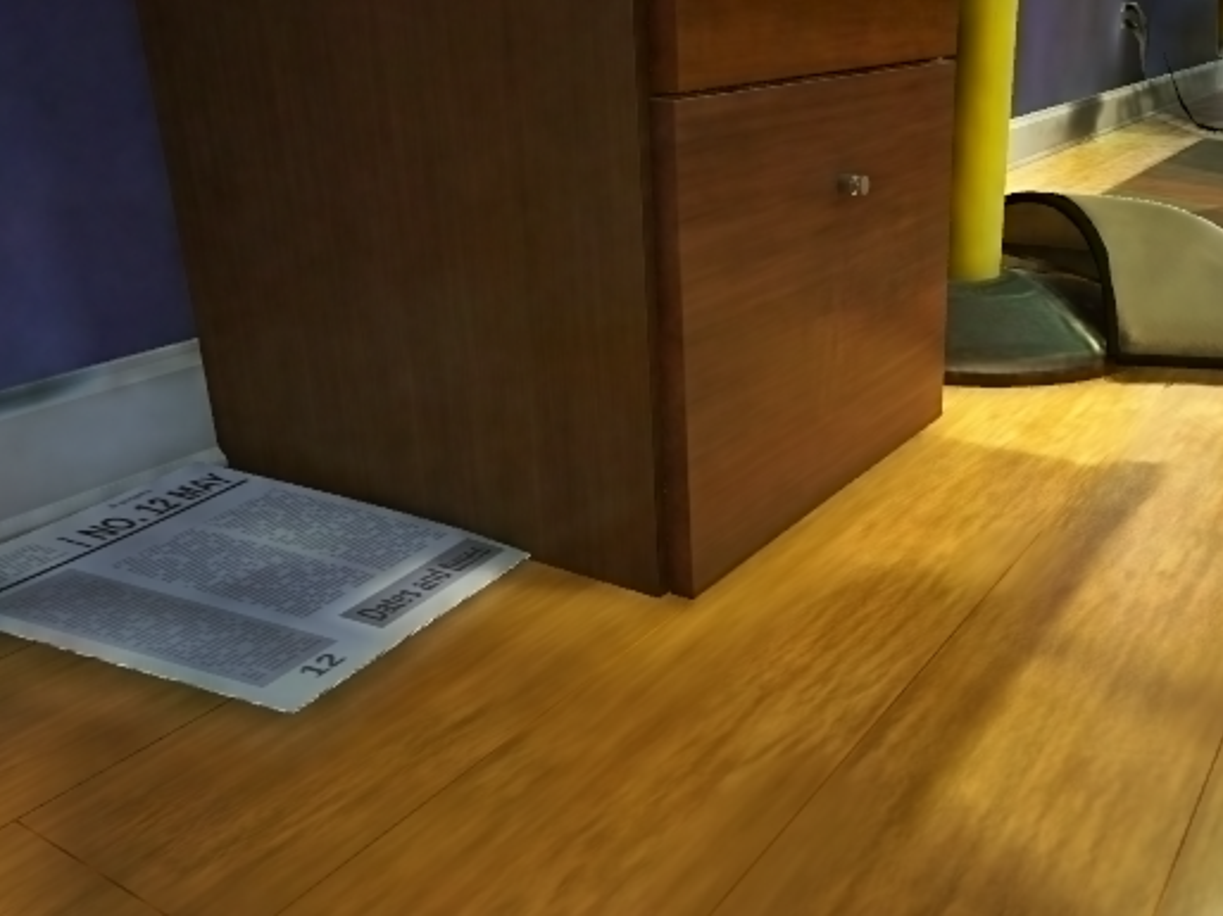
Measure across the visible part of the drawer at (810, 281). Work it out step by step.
Physical span ~ 26.7 cm
Edge pixels: (801, 78), (820, 506)
Span in the image = sqrt((820 - 801)**2 + (506 - 78)**2) = 428 px
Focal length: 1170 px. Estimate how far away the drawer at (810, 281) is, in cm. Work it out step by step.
Depth = focal length * physical span / span in the image = 1170 * 26.7 / 428 = 73.0 cm
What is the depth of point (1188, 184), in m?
1.910
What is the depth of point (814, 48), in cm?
65.5
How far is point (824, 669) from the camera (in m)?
0.577
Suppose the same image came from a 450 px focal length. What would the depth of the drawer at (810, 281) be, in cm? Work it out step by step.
Depth = focal length * physical span / span in the image = 450 * 26.7 / 428 = 28.1 cm
